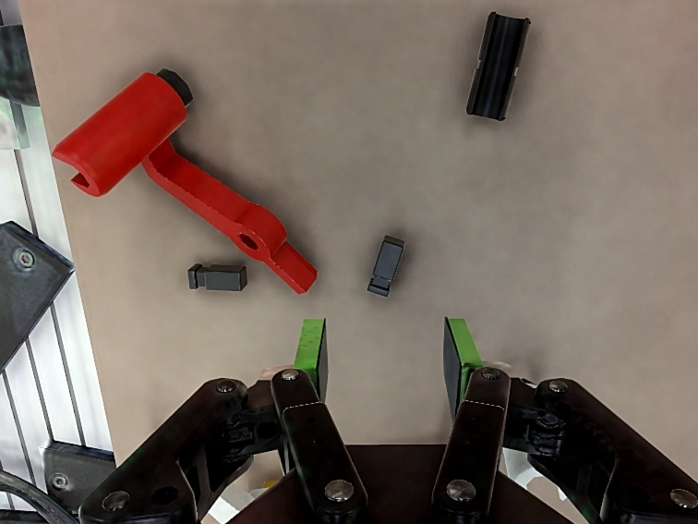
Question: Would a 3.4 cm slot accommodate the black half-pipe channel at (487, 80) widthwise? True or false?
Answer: true

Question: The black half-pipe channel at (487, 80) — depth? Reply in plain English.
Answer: Approximately 25.2 cm.

